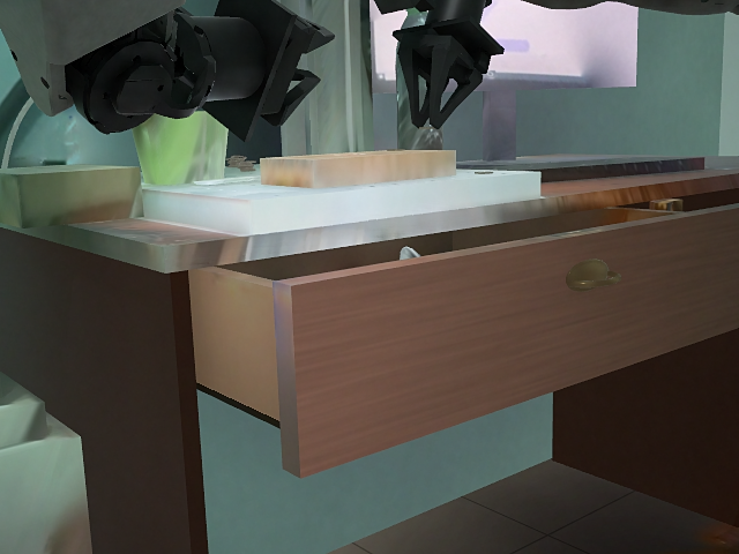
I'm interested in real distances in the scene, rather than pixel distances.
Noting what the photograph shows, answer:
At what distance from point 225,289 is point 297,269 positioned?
16.71 inches

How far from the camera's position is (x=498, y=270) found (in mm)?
660

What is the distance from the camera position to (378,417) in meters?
0.600

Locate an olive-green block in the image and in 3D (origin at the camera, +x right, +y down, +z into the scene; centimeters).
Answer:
(51, 197), at (-29.6, -7.4, 78.7)

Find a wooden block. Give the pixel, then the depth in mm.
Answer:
(363,171), 794 mm

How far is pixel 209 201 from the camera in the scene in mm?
731

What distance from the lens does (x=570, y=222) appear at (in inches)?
42.07

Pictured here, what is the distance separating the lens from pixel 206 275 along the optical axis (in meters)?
0.673

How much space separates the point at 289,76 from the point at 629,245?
0.350 metres

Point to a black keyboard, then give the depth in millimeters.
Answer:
[661,165], 1202 millimeters

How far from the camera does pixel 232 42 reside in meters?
0.571

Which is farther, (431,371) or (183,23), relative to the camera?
(431,371)

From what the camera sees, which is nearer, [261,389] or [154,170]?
[261,389]

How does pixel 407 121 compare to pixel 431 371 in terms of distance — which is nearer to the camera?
pixel 431 371

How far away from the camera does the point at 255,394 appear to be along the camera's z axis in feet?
2.090

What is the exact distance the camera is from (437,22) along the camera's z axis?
2.841ft

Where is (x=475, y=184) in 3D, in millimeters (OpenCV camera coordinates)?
(105, -92, 839)

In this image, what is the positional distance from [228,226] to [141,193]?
169mm

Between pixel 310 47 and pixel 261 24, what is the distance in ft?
0.139

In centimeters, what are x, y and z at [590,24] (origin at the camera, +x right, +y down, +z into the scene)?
(37.4, -42.7, 143.1)
